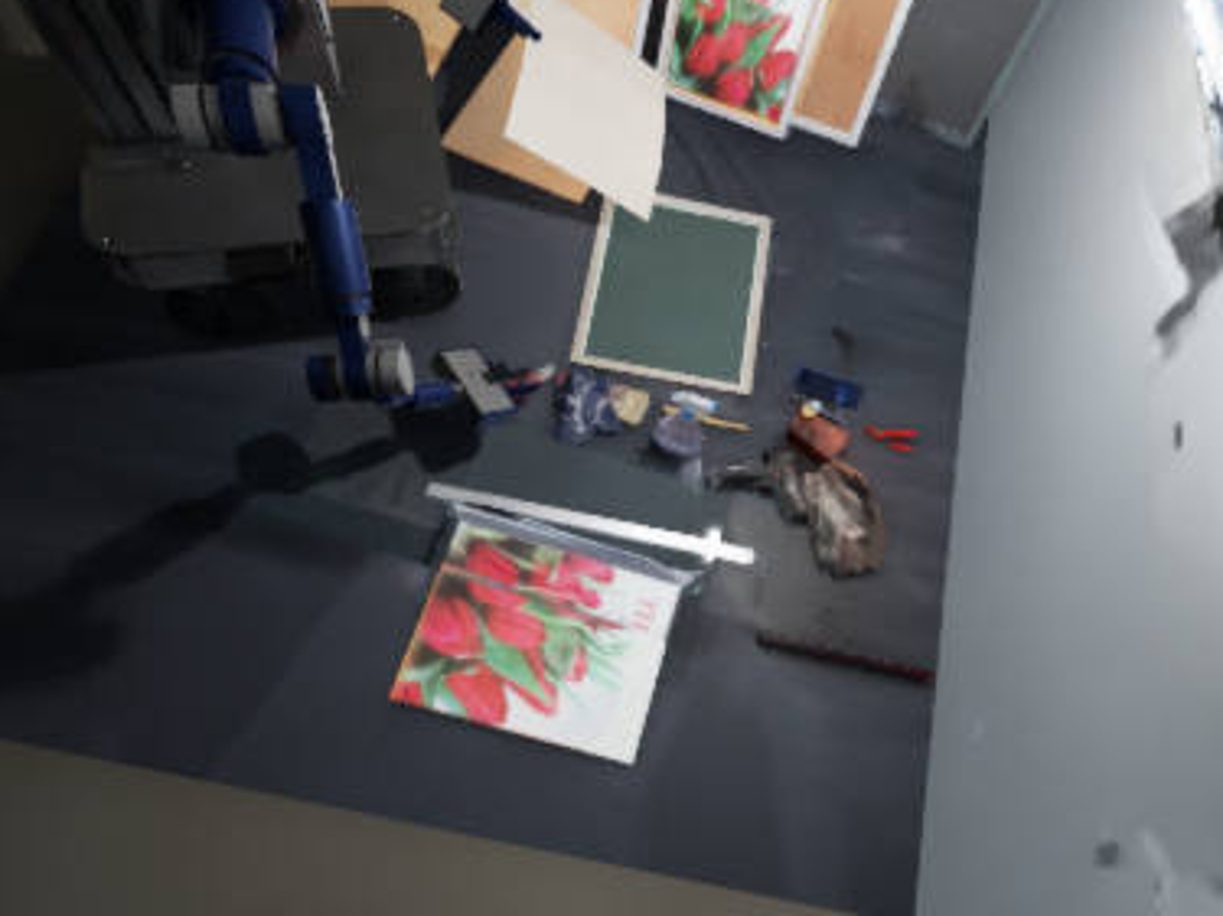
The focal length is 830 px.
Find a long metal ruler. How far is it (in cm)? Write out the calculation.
Position in the image: (611, 526)
Edges: (427, 489), (753, 557)
Apparent size = √((753 - 427)² + (557 - 489)²) = 333 px
Physical size ≈ 64.0 cm
Depth = focal length × physical size / apparent size = 830 × 64.0 / 333 = 159.5 cm
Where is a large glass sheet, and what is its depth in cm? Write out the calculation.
Position in the image: (543, 461)
Edges: (476, 454), (727, 508)
Apparent size = √((727 - 476)² + (508 - 454)²) = 257 px
Physical size ≈ 50.4 cm
Depth = focal length × physical size / apparent size = 830 × 50.4 / 257 = 162.8 cm
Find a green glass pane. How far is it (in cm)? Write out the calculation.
Position in the image: (696, 314)
Edges: (600, 275), (749, 304)
Apparent size = √((749 - 600)² + (304 - 275)²) = 152 px
Physical size ≈ 33.6 cm
Depth = focal length × physical size / apparent size = 830 × 33.6 / 152 = 183.5 cm
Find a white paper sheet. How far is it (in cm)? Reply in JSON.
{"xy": [559, 115], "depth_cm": 167.5}
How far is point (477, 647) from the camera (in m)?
1.488
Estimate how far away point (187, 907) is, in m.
1.286
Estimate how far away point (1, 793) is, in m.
1.299
